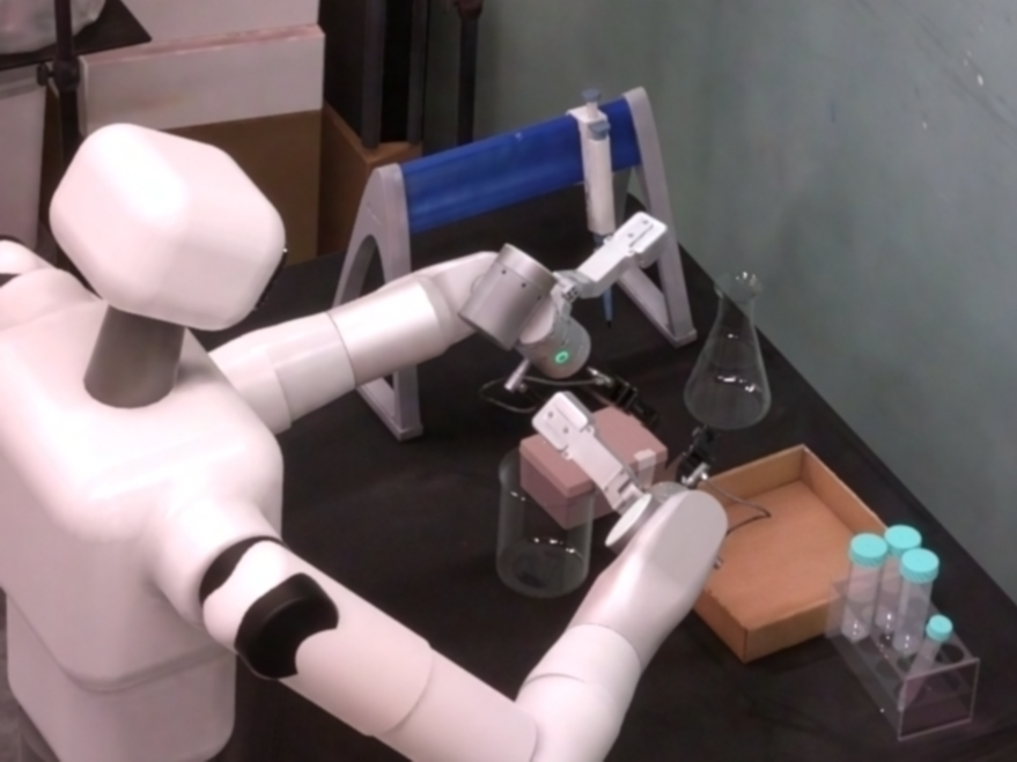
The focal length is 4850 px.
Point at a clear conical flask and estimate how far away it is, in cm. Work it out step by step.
Pixel: (724, 400)
Opposite edges: (727, 273), (727, 428)
Size in pixels = 428 − 273 = 155 px
Actual size ≈ 15.5 cm
Distance from the camera = focal length × actual size / size in pixels = 4850 × 15.5 / 155 = 485.0 cm
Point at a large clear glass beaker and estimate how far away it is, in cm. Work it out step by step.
Pixel: (539, 504)
Opposite edges: (498, 517), (592, 520)
Size in pixels = √((592 − 498)² + (520 − 517)²) = 94 px
Actual size ≈ 8.7 cm
Distance from the camera = focal length × actual size / size in pixels = 4850 × 8.7 / 94 = 448.9 cm
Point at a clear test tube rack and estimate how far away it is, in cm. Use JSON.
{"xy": [883, 665], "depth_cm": 447.7}
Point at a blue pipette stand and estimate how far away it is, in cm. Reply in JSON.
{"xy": [454, 183], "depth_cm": 461.8}
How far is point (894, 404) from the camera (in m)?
5.258
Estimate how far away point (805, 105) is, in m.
5.238
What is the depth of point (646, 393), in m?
4.778
